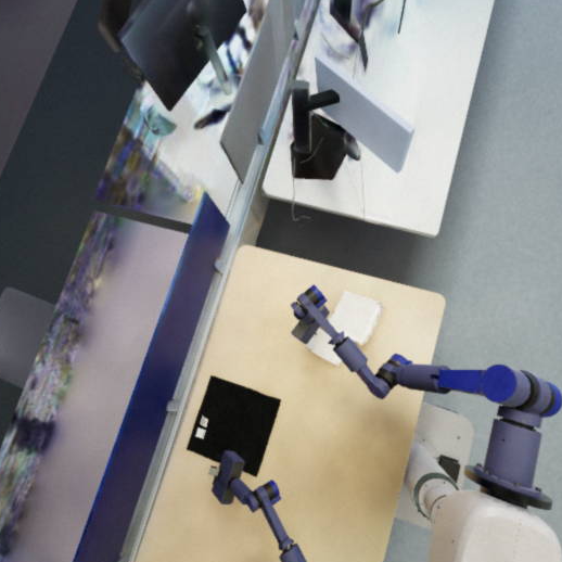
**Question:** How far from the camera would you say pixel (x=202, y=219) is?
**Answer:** I'd estimate 4.0 ft.

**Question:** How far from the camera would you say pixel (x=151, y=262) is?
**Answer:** 5.5 ft, roughly.

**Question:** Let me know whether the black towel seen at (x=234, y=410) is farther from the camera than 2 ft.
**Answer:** Yes

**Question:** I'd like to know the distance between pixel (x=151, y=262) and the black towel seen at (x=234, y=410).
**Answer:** Roughly 2.6 ft.

